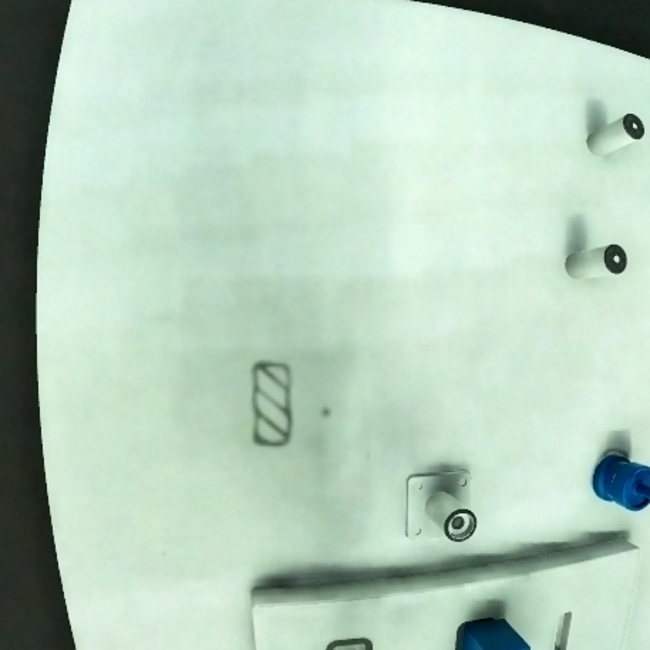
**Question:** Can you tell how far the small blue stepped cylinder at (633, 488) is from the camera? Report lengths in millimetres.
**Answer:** 126 mm

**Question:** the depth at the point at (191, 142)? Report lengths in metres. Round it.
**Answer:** 0.12 m

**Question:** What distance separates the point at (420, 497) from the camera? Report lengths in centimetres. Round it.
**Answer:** 13 cm

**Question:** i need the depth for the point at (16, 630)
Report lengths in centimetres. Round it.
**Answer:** 12 cm

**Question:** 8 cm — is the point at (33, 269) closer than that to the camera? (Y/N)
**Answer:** N

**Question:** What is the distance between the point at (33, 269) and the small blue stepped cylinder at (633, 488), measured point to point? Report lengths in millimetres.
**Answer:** 172 mm

